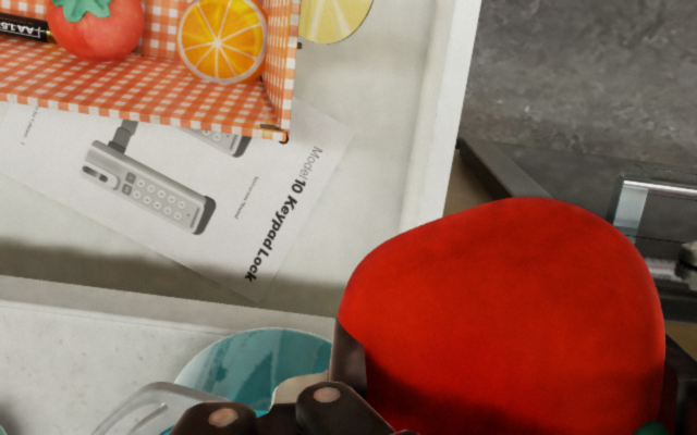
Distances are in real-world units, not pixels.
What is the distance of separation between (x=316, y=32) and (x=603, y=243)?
8.82 inches

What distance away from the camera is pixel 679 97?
113.7cm

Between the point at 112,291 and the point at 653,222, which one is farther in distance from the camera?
the point at 653,222

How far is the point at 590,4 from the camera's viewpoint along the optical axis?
1.096 meters

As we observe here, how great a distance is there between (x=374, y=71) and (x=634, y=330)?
33.1cm

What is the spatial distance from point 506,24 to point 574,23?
11.5 centimetres

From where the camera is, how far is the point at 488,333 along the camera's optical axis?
121 mm

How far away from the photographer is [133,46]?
1.301 feet

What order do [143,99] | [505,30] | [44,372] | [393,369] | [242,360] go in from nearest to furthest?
[393,369]
[242,360]
[44,372]
[143,99]
[505,30]

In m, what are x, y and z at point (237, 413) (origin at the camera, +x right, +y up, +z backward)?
(-0.019, -0.035, -0.114)

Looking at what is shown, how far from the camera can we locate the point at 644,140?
116.0 cm

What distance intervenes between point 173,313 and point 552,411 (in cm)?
23.8

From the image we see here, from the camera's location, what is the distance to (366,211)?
457mm

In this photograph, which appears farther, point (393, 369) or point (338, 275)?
point (338, 275)

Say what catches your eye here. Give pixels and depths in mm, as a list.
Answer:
- orange half plush toy (214, 46): 378 mm

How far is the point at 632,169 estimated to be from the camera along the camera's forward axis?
91.5 cm

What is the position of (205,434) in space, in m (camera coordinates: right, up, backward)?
(-0.024, -0.036, -0.108)

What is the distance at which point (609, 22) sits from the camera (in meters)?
1.103
